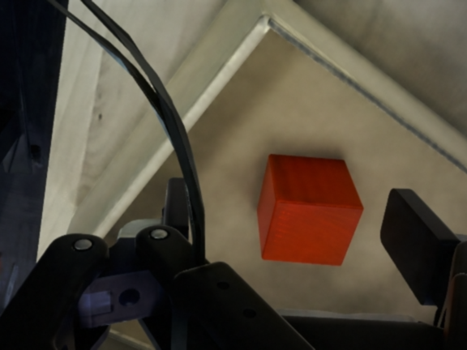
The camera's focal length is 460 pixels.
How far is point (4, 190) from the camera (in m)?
1.495
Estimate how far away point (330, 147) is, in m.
0.304
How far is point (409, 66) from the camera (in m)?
0.273
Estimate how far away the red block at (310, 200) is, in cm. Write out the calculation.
Real size ~ 6.9 cm
Edge pixels: (305, 263), (314, 157)
Size in the image = sqrt((314 - 305)**2 + (263 - 157)**2) = 106 px
Distance from the camera = focal length * real size / size in the image = 460 * 6.9 / 106 = 29.9 cm
